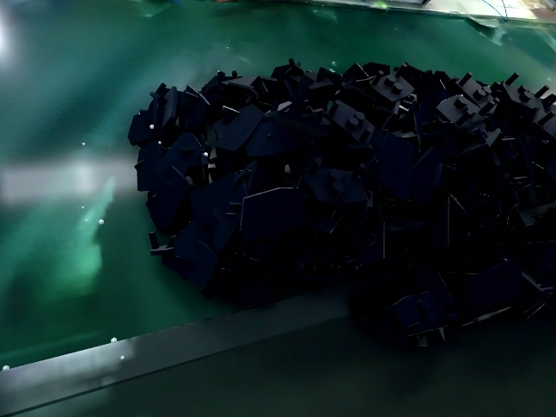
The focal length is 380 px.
(1) how far away is the spot at 296,260 from the camera in this shot
In centimetres, please.
Solution: 32.8 cm
(2) Distance of the spot at 527,101 from camera < 100 cm? Return a boolean.
Solution: true
(3) How far off is the spot at 64,66 from the spot at 285,129, in centimetres?
Solution: 28.8 cm
(4) How far away does the spot at 374,82 sit from the point where this was shot, in centimetres?
Solution: 39.2 cm
(5) the spot at 64,66 or the spot at 508,204 nearer to camera
Solution: the spot at 508,204
(6) Tell me the distance between the spot at 508,204 and the spot at 527,101. In centimetres, please.
Solution: 14.3 cm
(7) Judging from the image, how far is the spot at 374,82 from the spot at 296,260, in centimetres?
Solution: 20.5 cm
(8) What is the depth value of the spot at 285,129, in centimetres?
Solution: 33.2 cm
